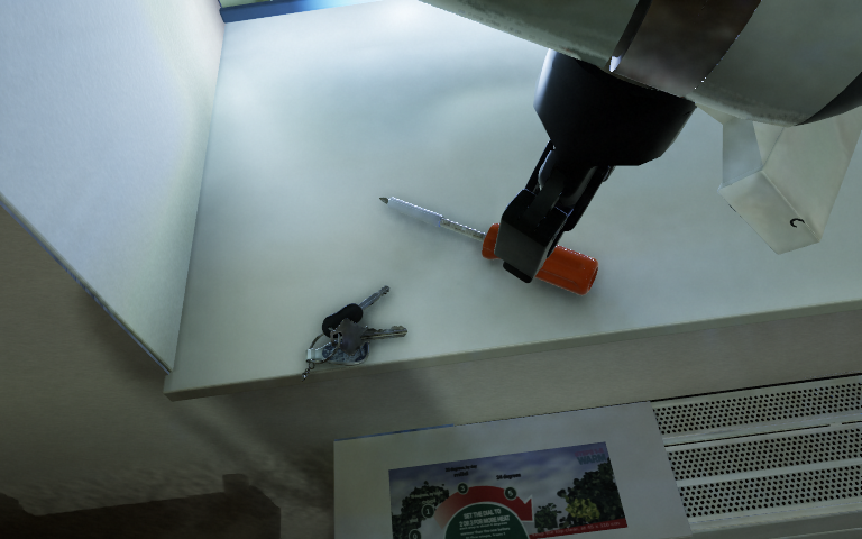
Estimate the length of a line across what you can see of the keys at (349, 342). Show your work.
Physical size ≈ 4.3 cm
Opposite edges: (335, 313), (360, 363)
Size in the image = sqrt((360 - 335)^2 + (363 - 313)^2) = 56 px
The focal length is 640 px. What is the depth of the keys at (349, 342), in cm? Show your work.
Depth = focal length * physical size / size in the image = 640 * 4.3 / 56 = 49.1 cm
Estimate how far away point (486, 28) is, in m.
0.680
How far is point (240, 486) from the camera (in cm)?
69.4
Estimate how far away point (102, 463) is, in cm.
60.2
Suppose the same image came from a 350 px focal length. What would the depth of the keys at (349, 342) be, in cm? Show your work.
Depth = focal length * physical size / size in the image = 350 * 4.3 / 56 = 26.9 cm
